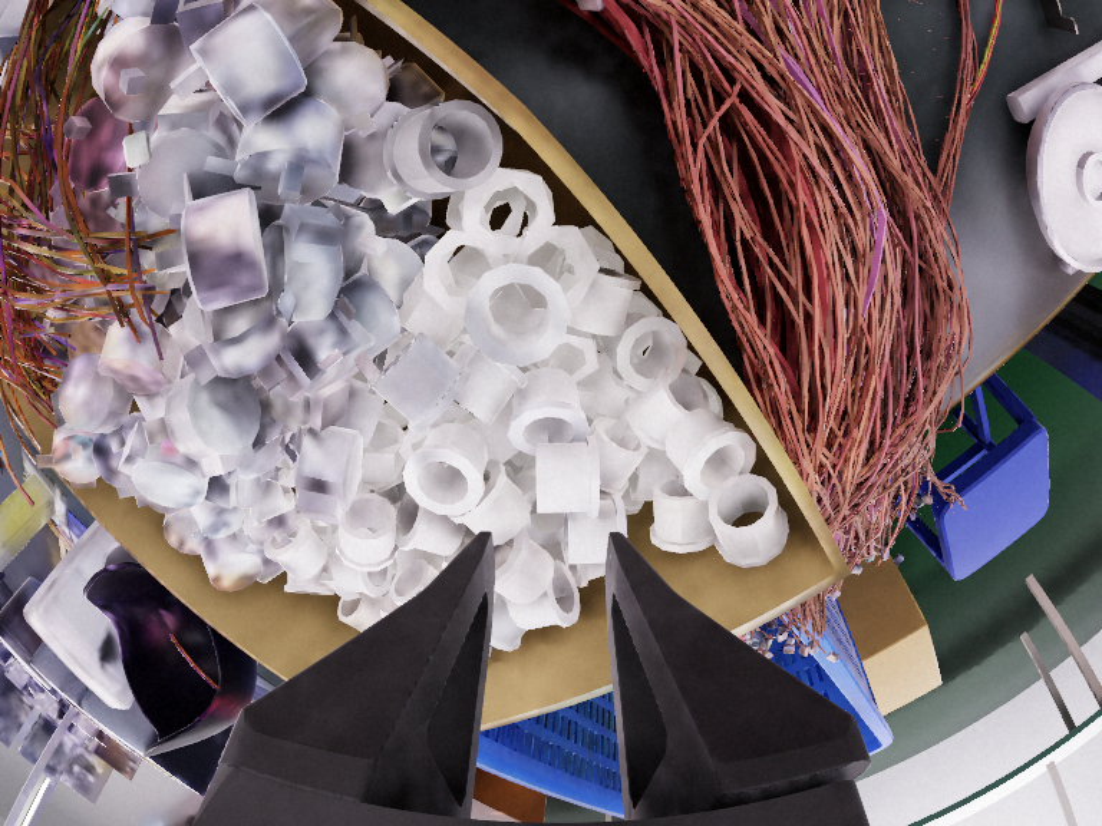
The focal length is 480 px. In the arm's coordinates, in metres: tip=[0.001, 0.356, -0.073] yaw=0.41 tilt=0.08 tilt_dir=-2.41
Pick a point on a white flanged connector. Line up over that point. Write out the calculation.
White flanged connector: pixel (578, 469)
Where the gripper would land: (556, 502)
Error right in the picture ~ 0.006 m
Error up in the picture ~ 0.008 m
Picture right, in the arm's axes = (cos(yaw), sin(yaw)) = (cos(0.41), sin(0.41)) = (0.917, 0.399)
Picture up, in the arm's axes = (-sin(yaw), cos(yaw)) = (-0.399, 0.917)
Move = error right * picture right + error up * picture up = 0.006 * (0.917, 0.399) + 0.008 * (-0.399, 0.917) = (0.002, 0.010) m
Goal = tip + move = (0.001, 0.356) + (0.002, 0.010) = (0.003, 0.366) m
Distance to move = sqrt(0.002**2 + 0.010**2) = 0.010 m
Lined up before the move (within 0.02 m)? 0.010 < 0.02, so yes
